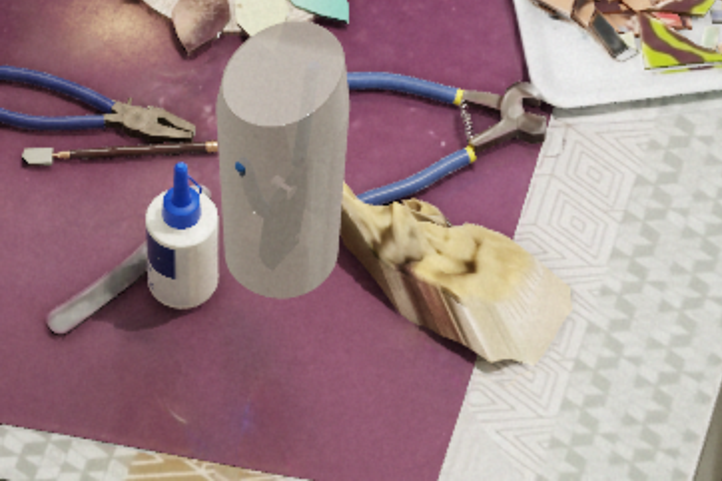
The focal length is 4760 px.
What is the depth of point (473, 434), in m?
3.75
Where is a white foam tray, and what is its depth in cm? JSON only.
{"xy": [583, 62], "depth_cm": 396.2}
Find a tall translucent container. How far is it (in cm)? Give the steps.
Location: (296, 230)
Edges: (219, 159), (345, 159)
Apparent size = 345 - 219 = 126 px
Physical size ≈ 9.7 cm
Distance = focal length · physical size / apparent size = 4760 · 9.7 / 126 = 366.4 cm
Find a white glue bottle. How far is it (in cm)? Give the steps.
Location: (180, 252)
Edges: (147, 250), (217, 250)
Apparent size = 217 - 147 = 70 px
Physical size ≈ 5.5 cm
Distance = focal length · physical size / apparent size = 4760 · 5.5 / 70 = 374.0 cm
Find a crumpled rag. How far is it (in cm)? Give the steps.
Location: (469, 264)
Edges: (417, 325), (469, 223)
Apparent size = √((469 - 417)² + (325 - 223)²) = 114 px
Physical size ≈ 9.6 cm
Distance = focal length · physical size / apparent size = 4760 · 9.6 / 114 = 400.8 cm
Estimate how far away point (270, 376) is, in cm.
377.1
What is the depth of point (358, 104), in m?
3.93
